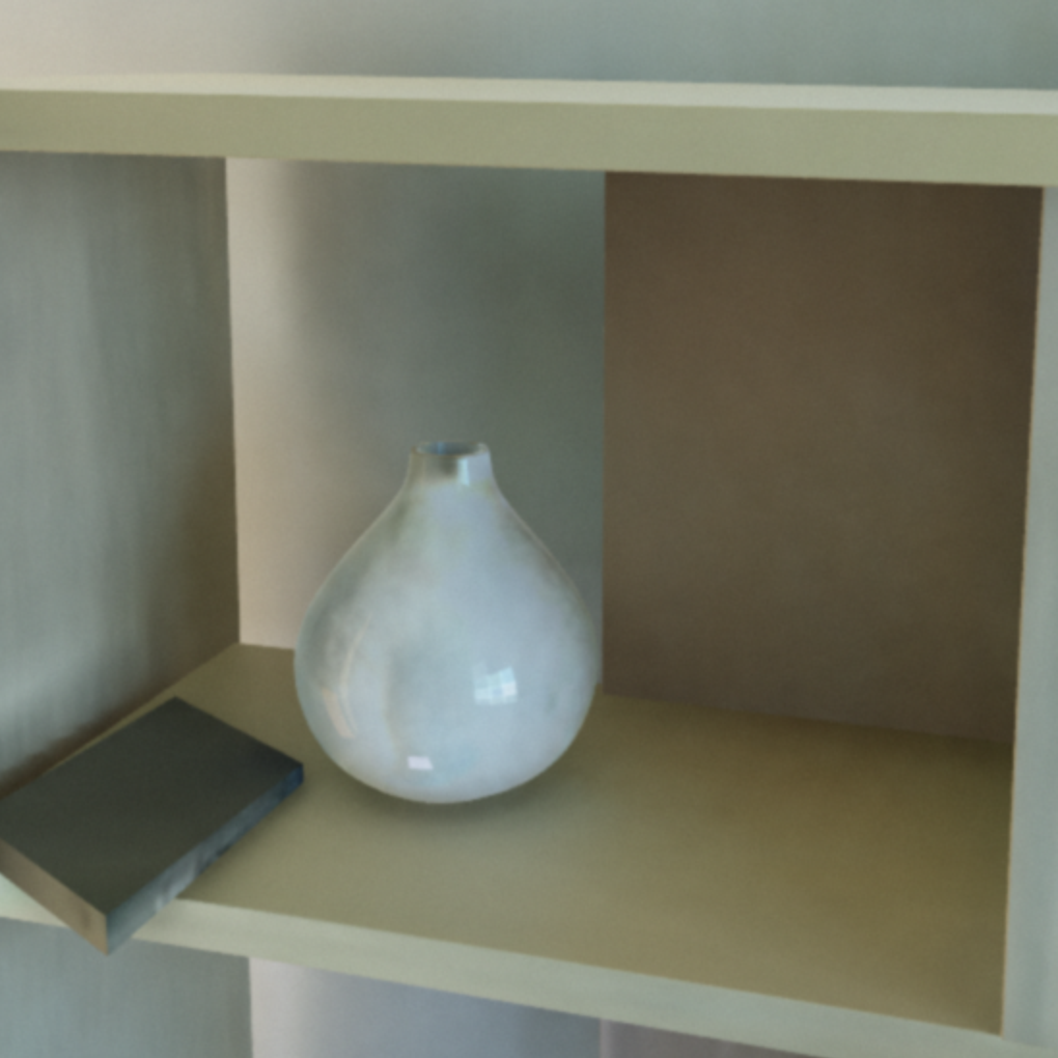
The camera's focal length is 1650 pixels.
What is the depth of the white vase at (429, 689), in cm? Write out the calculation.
True size ≈ 10.9 cm
Edges: (367, 784), (533, 533)
Apparent size = √((533 − 367)² + (784 − 533)²) = 301 px
Distance = focal length × true size / apparent size = 1650 × 10.9 / 301 = 59.8 cm
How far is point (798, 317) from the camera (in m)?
0.68
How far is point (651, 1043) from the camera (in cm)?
75.8
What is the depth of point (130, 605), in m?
0.70
